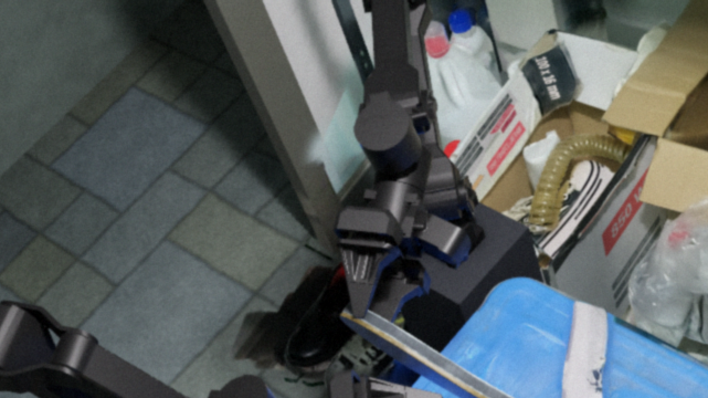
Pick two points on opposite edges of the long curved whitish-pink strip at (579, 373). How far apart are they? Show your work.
Actual size ≈ 4.4 cm
Edges: (563, 373), (602, 374)
Size in the image = √((602 - 563)² + (374 - 373)²) = 39 px
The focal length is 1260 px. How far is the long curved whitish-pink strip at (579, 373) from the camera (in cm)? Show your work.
Depth = focal length · actual size / size in the image = 1260 · 4.4 / 39 = 142.2 cm
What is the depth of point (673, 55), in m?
1.93
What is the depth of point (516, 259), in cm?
161.6
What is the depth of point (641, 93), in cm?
190.8
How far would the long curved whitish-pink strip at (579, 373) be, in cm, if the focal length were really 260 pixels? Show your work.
Depth = focal length · actual size / size in the image = 260 · 4.4 / 39 = 29.3 cm
